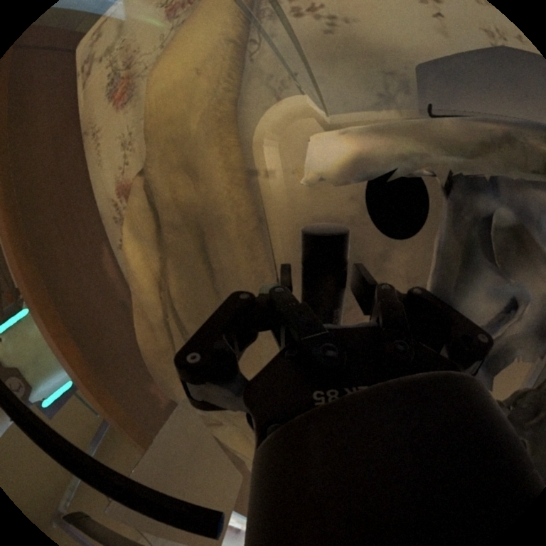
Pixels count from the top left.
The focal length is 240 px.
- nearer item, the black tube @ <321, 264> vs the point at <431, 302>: the point at <431, 302>
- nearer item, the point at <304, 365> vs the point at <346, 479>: the point at <346, 479>
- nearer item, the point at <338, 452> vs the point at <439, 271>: the point at <338, 452>
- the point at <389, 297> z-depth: 0.113 m
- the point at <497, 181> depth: 0.073 m
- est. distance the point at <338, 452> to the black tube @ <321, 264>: 0.121 m
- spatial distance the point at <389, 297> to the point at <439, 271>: 0.038 m
